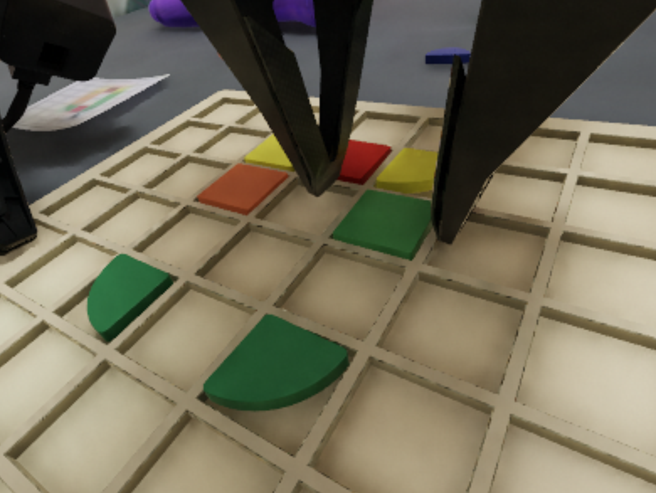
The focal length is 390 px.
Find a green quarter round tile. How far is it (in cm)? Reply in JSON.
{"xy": [113, 305], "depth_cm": 10.9}
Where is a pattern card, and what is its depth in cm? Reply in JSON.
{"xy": [73, 108], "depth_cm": 25.8}
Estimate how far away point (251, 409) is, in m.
0.085
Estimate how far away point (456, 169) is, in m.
0.080
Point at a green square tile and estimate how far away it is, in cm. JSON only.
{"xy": [375, 219], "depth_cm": 11.9}
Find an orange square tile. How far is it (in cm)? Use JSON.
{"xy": [253, 190], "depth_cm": 14.1}
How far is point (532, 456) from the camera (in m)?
0.071
